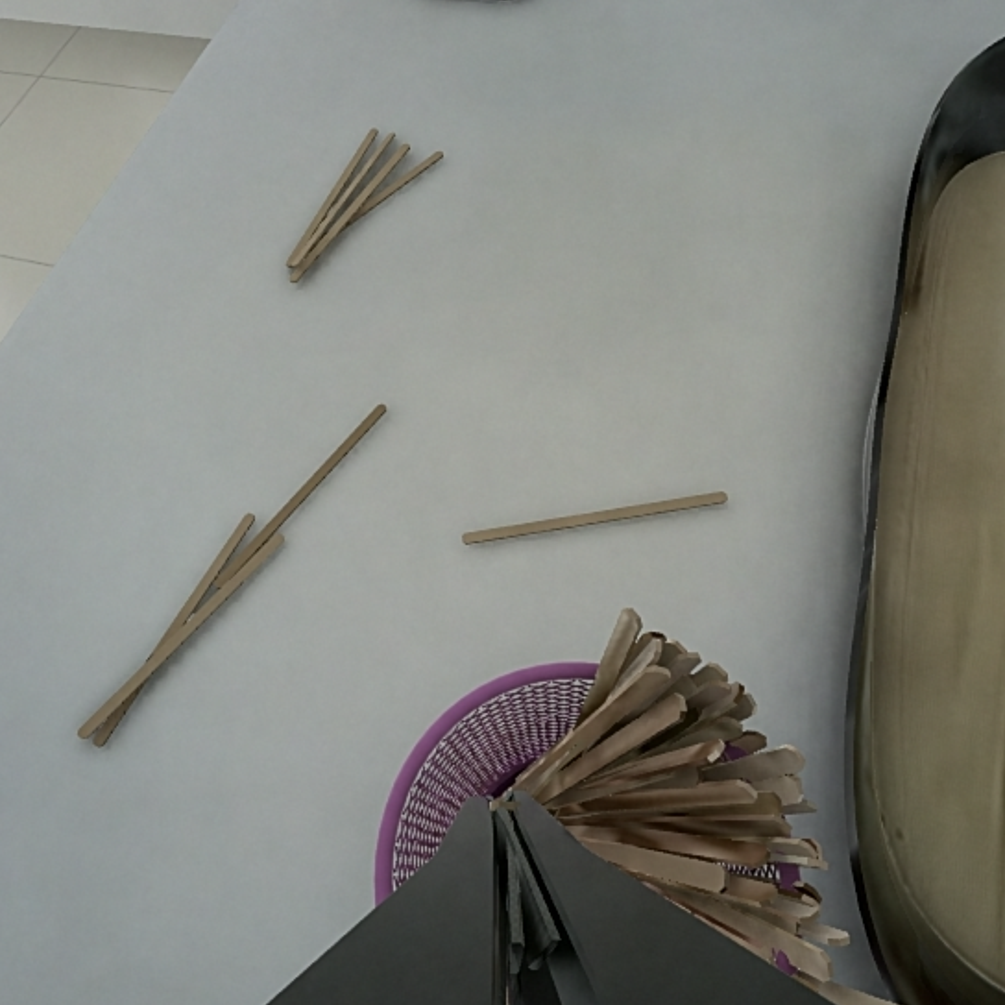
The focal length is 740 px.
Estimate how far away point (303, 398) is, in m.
0.35
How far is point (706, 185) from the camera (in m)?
0.38
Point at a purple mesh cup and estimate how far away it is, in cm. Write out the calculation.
Location: (536, 675)
Edges: (377, 847), (567, 661)
Size in the image = sqrt((567 - 377)^2 + (847 - 661)^2) = 266 px
True size: about 6.1 cm
Depth = focal length * true size / size in the image = 740 * 6.1 / 266 = 17.0 cm
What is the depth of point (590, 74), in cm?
42.3
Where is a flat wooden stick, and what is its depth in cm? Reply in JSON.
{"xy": [677, 869], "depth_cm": 17.0}
